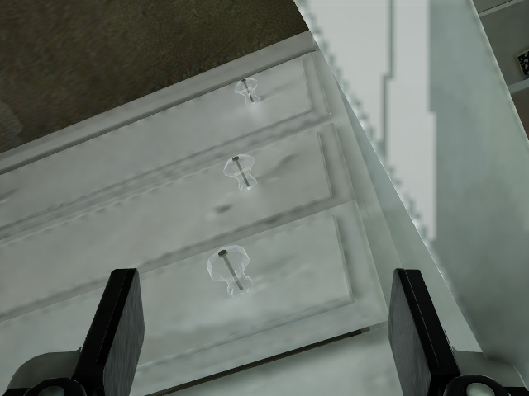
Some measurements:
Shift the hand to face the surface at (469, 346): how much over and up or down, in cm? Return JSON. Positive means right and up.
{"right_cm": 12, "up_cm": -16}
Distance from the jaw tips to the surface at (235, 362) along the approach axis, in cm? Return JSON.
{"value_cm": 18}
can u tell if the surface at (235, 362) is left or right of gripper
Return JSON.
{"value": "left"}
